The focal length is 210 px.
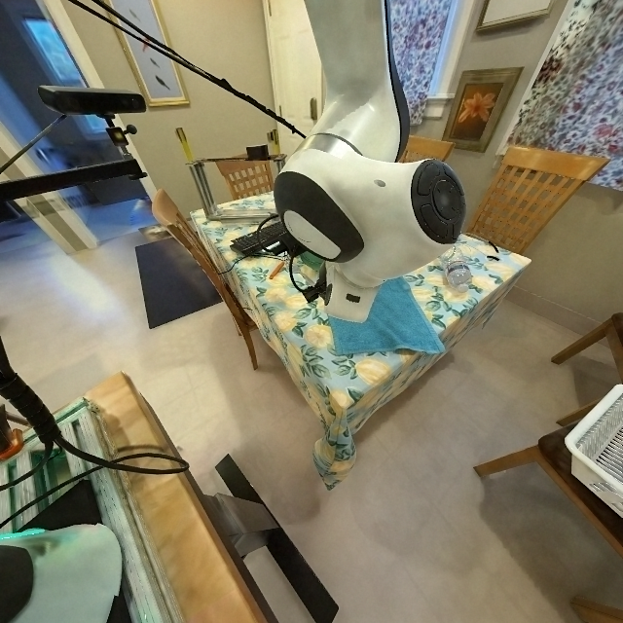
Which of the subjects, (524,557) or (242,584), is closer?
(242,584)

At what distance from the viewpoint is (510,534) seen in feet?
2.679

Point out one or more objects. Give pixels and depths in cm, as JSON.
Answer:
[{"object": "chair", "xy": [550, 461], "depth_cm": 63.4}]

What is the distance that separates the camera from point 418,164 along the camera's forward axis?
6.59 inches

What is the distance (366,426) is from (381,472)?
19.2cm

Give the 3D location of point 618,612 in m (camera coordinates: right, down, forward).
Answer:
(0.872, 0.855, 0.606)

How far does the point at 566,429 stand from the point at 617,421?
0.407 feet

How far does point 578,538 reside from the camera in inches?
31.61

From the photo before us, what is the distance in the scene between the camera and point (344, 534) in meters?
0.834

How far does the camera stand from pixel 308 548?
0.812 metres

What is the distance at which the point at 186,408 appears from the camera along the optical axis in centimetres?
119.6

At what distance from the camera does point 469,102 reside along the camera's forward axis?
4.477ft

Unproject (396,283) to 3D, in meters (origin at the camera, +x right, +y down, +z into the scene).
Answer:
(0.286, -0.093, 0.716)

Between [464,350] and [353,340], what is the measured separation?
1217 millimetres

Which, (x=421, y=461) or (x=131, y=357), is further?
(x=131, y=357)

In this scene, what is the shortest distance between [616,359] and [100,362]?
2798mm

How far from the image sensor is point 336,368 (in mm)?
513
